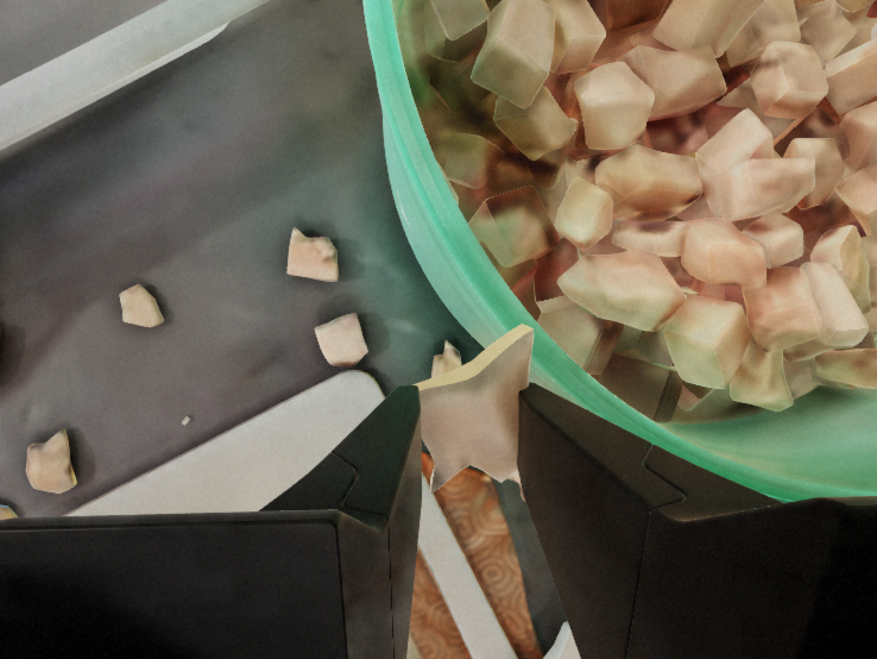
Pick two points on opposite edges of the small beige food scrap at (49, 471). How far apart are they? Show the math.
Real span ≈ 2.3 cm
Edge pixels: (44, 442), (54, 492)
Span in the image = √((54 − 44)² + (492 − 442)²) = 51 px
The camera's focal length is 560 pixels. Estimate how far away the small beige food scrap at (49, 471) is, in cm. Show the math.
Distance from the camera = focal length × real span / span in the image = 560 × 2.3 / 51 = 25.3 cm
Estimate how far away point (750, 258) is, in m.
0.17
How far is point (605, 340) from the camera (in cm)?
19.7
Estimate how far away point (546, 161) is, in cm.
20.8
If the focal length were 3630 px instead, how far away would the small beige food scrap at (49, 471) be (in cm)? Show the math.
Distance from the camera = focal length × real span / span in the image = 3630 × 2.3 / 51 = 163.7 cm
